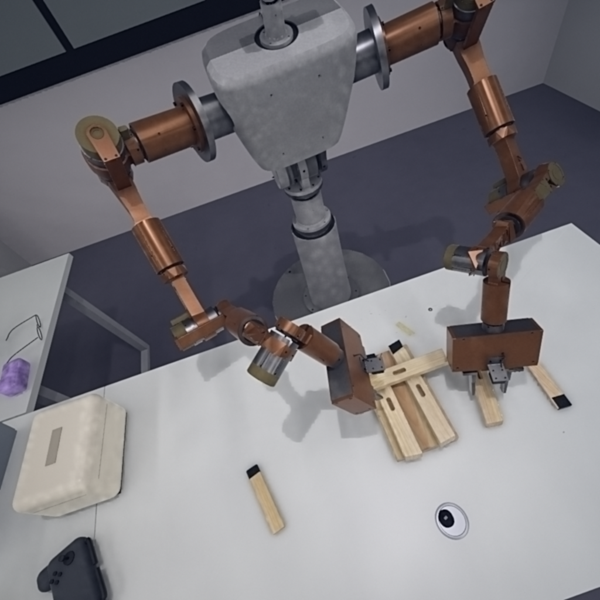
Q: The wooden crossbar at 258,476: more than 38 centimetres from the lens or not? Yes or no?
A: Yes
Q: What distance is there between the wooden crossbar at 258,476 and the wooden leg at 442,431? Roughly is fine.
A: 40 centimetres
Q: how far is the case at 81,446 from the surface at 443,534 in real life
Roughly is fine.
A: 76 centimetres
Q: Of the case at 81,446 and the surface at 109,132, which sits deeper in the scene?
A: The case at 81,446
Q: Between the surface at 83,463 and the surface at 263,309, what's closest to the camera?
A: The surface at 83,463
